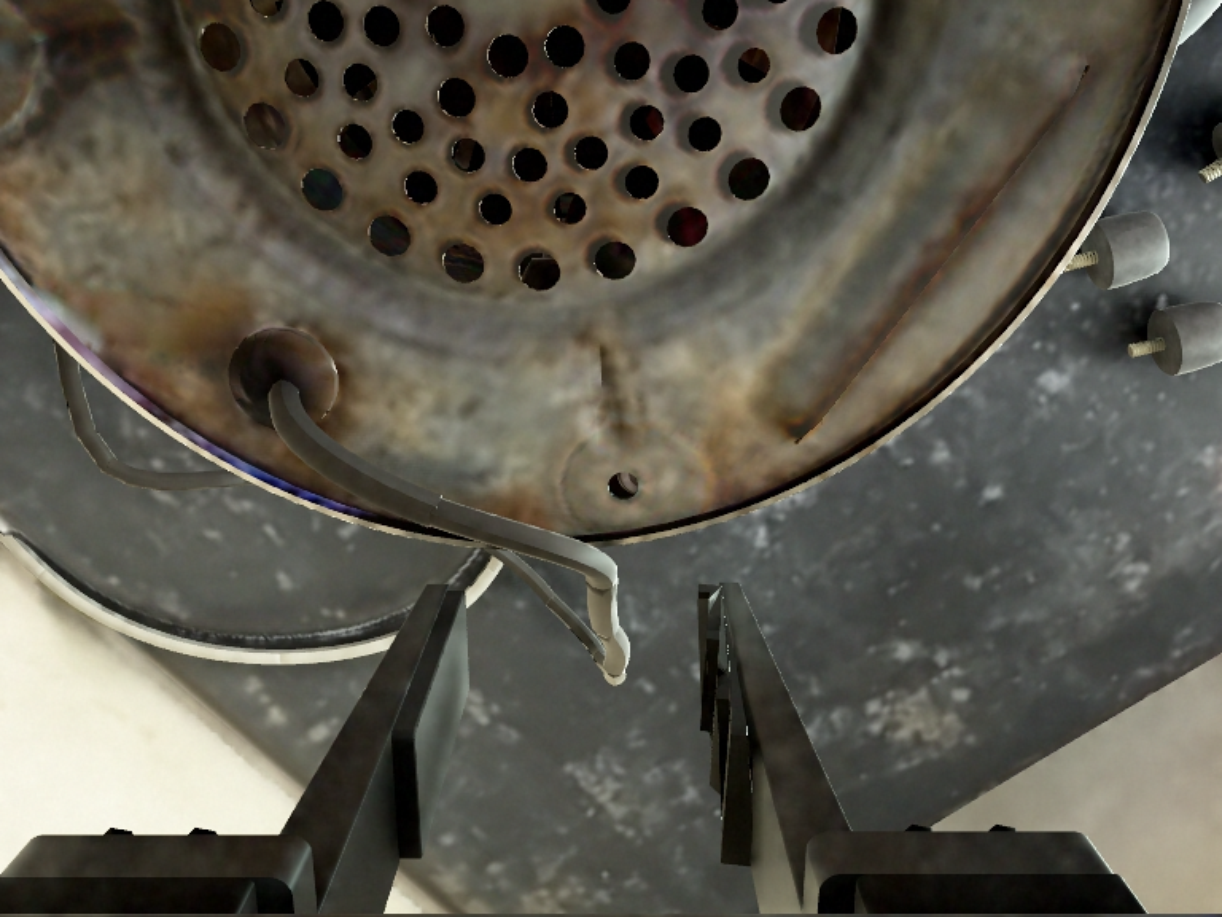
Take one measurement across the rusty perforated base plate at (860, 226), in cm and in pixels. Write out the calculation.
Physical span ≈ 15.4 cm
Opposite edges: (15, 268), (1045, 268)
Apparent span = 1045 − 15 = 1030 px
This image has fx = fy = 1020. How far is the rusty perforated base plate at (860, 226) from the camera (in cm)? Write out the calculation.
Depth = focal length × physical span ÷ apparent span = 1020 × 15.4 ÷ 1030 = 15.3 cm
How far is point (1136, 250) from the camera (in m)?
0.29
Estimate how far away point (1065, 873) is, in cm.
9.0
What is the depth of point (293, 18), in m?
0.14
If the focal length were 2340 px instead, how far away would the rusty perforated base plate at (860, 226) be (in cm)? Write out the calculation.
Depth = focal length × physical span ÷ apparent span = 2340 × 15.4 ÷ 1030 = 35.0 cm
